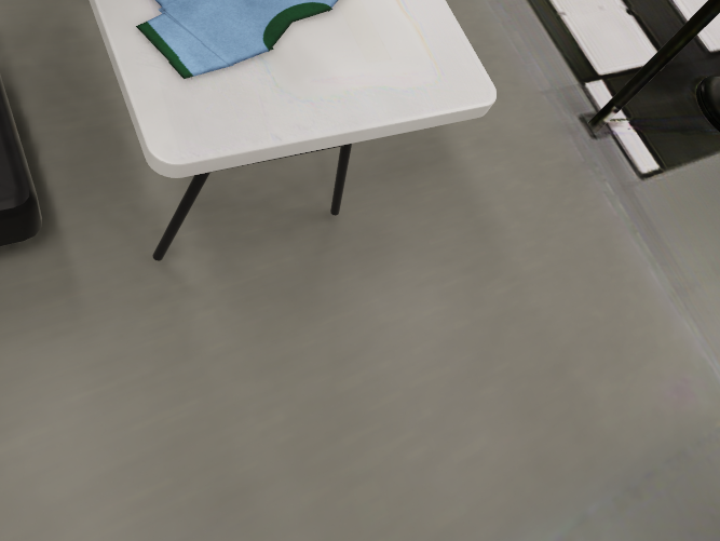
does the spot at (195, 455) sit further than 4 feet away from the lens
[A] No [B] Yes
B
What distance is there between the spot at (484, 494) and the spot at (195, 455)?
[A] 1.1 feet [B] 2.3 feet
B
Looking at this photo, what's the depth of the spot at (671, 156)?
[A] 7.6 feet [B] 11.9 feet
A
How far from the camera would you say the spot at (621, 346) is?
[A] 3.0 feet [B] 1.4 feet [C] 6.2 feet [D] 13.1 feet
C
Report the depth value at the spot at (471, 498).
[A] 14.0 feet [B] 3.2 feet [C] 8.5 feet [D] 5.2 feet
D
